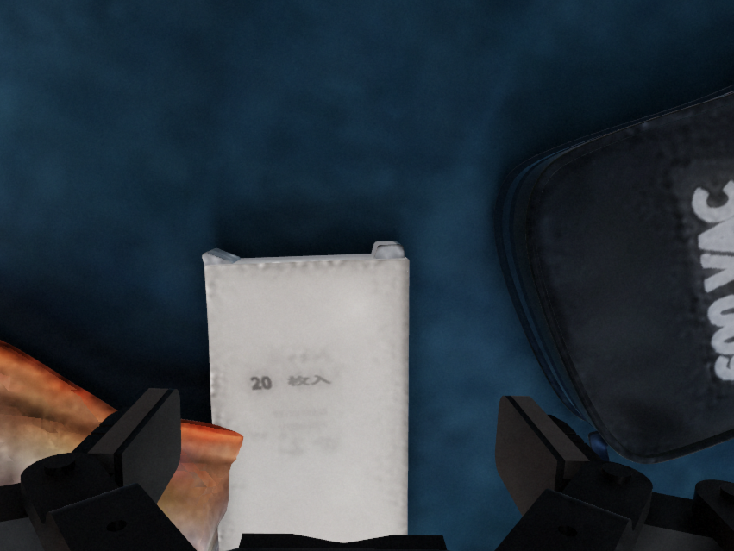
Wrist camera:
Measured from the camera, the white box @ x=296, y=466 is 20 centimeters away.
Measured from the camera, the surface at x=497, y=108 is 21 centimeters away.
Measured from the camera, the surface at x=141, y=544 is 7 centimeters away.
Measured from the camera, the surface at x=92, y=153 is 20 centimeters away.
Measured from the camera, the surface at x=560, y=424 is 13 centimeters away.
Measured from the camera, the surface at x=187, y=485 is 19 centimeters away.
